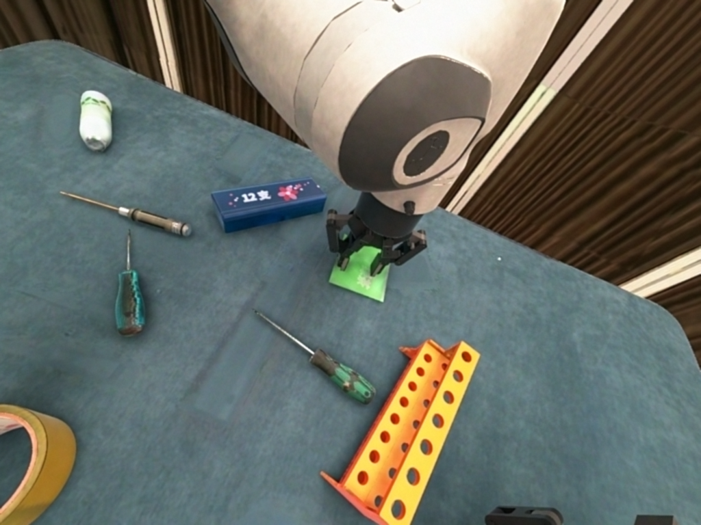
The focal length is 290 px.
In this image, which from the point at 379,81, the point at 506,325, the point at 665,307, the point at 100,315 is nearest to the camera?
the point at 379,81

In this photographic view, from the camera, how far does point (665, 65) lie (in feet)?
1.840

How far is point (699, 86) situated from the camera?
555 mm

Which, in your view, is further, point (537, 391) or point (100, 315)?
point (537, 391)

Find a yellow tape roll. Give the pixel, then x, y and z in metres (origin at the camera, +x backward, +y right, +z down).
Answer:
[55, 437], at (-0.241, -0.246, 0.145)

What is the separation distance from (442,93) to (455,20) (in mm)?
39

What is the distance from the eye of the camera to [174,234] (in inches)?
16.05

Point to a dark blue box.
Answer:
[302, 195]

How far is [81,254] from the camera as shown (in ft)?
1.183

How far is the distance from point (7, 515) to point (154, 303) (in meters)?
0.195

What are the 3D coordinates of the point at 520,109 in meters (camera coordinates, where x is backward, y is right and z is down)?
(-0.737, 0.433, -0.390)

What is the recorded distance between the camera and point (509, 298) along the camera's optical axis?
501 mm

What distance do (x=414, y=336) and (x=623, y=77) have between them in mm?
710

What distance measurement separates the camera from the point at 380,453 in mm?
275

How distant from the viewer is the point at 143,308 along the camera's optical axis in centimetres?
33.4

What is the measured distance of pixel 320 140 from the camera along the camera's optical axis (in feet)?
0.541

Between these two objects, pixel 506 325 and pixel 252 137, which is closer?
pixel 506 325

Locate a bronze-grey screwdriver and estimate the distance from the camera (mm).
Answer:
(177, 229), 398 mm

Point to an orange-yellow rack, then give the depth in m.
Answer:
[419, 378], 0.324 m

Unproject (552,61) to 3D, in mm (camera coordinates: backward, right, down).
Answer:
(-645, 451, -449)

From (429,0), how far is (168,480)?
1.367ft
